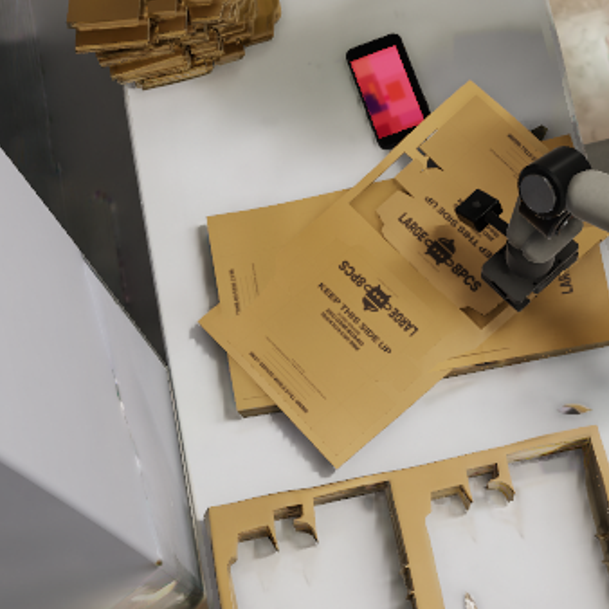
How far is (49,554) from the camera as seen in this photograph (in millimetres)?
1325

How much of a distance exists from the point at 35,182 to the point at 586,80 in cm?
113.6

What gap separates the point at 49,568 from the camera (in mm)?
1383

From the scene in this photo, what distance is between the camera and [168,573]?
1537 millimetres

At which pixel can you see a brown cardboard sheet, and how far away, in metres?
(325,381), 1.745 metres

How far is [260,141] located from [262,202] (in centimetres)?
9.5

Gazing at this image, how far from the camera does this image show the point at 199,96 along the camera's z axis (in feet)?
6.439

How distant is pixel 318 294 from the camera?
1.793 metres

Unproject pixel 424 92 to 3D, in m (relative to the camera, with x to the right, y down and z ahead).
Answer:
(0.165, -0.293, 1.913)

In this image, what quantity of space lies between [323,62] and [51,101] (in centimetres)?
108.4

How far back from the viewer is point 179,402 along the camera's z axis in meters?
1.803

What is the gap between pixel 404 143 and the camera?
1846mm

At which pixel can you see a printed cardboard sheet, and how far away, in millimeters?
(582, 299), 1741 millimeters

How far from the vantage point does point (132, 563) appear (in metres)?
1.445

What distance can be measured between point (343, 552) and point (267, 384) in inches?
9.39

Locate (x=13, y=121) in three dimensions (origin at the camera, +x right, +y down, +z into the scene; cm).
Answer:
(-62.5, -39.2, 286.8)
